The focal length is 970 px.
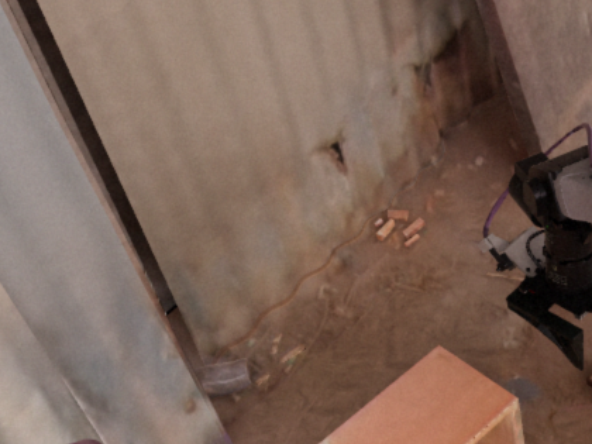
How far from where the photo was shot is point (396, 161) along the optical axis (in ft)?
5.307

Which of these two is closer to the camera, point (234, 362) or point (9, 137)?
point (9, 137)

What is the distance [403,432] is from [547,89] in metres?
0.665

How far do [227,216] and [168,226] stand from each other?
4.11 inches

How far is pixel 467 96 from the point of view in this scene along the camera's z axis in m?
1.745

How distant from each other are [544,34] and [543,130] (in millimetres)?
145

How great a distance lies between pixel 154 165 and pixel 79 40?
0.199 m

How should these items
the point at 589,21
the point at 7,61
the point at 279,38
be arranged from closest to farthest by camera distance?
the point at 7,61 → the point at 279,38 → the point at 589,21

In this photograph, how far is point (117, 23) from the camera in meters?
1.148

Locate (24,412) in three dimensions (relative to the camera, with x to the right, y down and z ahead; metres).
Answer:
(-0.286, 0.201, 1.033)

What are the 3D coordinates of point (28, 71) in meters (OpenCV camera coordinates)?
(-0.255, -0.144, 0.950)

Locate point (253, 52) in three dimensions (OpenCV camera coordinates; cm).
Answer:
(-5.7, -22.4, 131.0)

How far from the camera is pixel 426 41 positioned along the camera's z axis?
1570 millimetres

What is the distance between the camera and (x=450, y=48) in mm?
1663

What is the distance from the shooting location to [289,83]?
4.563 ft

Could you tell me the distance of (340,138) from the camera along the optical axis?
4.914 feet

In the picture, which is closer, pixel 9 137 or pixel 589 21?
pixel 9 137

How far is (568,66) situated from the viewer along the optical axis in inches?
60.94

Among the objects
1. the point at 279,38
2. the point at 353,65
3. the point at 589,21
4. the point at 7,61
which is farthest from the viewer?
the point at 589,21

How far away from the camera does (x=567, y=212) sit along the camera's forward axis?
1.019m

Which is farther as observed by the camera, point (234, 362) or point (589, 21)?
point (589, 21)

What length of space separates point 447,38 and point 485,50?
0.379ft

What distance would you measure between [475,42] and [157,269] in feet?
2.250
